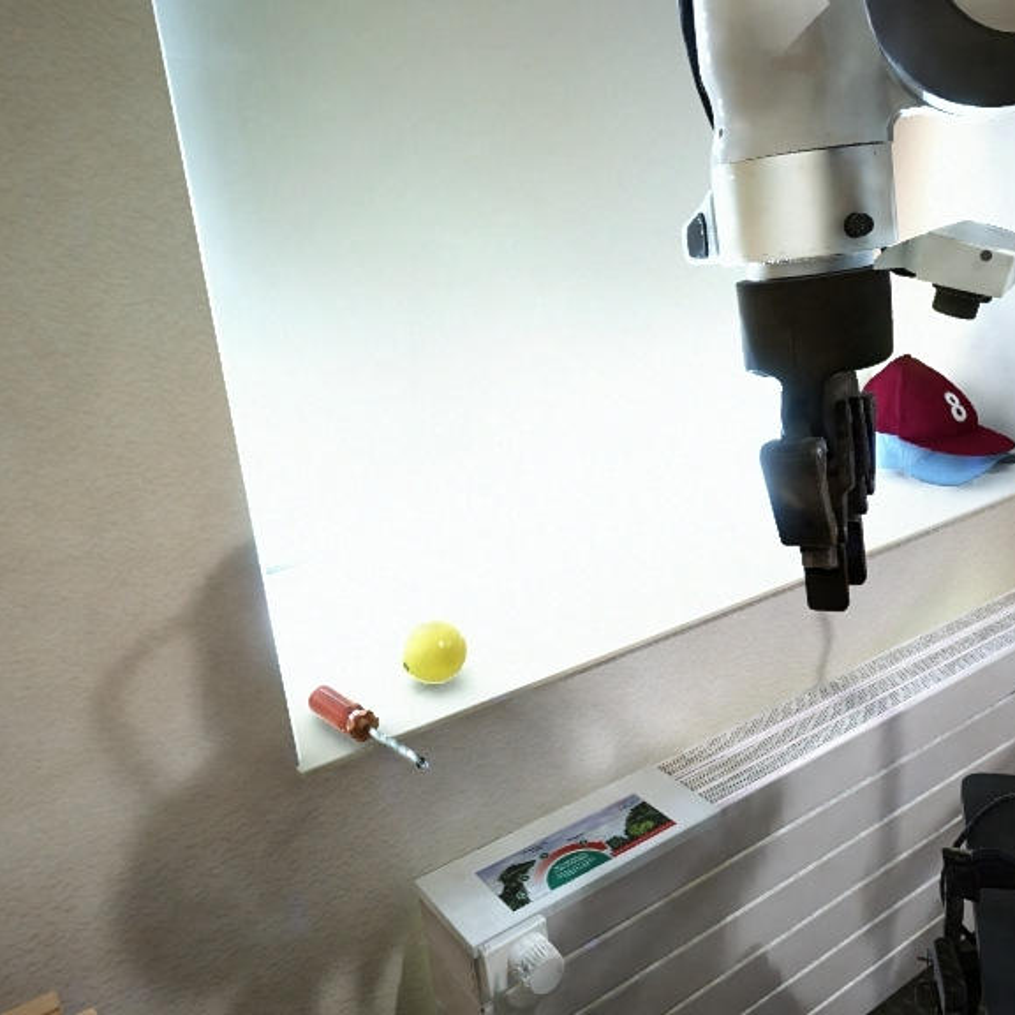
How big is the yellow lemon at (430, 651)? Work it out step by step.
Real span ≈ 6.6 cm
Edges: (400, 651), (466, 651)
Apparent span = 466 - 400 = 66 px
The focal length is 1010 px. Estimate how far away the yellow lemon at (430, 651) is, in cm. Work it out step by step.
Distance from the camera = focal length × real span / apparent span = 1010 × 6.6 / 66 = 101.0 cm
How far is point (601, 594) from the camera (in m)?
1.230
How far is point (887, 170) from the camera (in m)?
0.467
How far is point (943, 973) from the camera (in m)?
0.708
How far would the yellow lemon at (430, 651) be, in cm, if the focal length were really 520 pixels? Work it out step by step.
Distance from the camera = focal length × real span / apparent span = 520 × 6.6 / 66 = 52.0 cm
